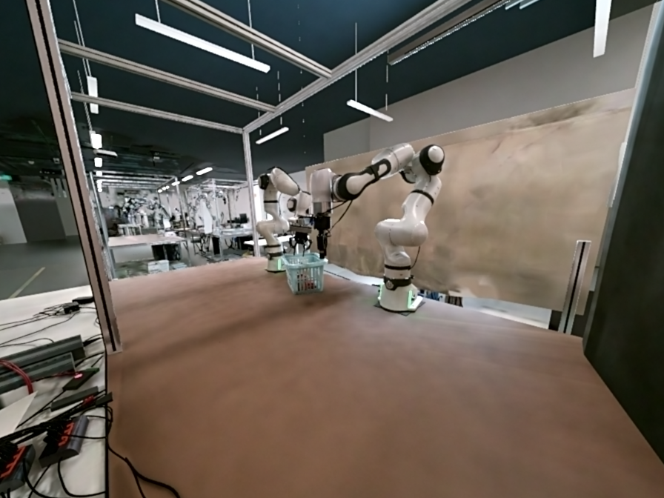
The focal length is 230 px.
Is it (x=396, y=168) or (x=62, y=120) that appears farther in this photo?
(x=396, y=168)

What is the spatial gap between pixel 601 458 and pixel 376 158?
98.6 cm

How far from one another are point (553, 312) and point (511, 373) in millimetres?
1605

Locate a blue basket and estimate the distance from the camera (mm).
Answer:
(292, 267), 1185 mm

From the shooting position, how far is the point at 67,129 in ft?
2.06

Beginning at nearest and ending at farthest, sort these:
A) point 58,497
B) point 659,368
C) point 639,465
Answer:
point 58,497, point 639,465, point 659,368

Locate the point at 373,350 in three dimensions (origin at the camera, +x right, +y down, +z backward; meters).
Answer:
(0.130, 0.339, -0.742)

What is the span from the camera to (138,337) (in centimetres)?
82.0

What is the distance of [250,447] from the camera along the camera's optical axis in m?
0.42

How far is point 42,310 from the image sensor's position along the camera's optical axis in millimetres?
1087

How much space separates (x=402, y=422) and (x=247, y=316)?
2.451 ft

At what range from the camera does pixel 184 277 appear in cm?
164.0

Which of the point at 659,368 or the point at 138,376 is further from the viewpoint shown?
the point at 138,376

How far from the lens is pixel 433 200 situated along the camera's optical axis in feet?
3.36

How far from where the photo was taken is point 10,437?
15.59 inches

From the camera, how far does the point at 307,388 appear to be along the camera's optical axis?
57.3cm

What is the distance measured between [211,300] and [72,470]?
2.760ft

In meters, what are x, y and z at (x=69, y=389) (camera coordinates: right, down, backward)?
(-0.696, 0.373, -0.541)
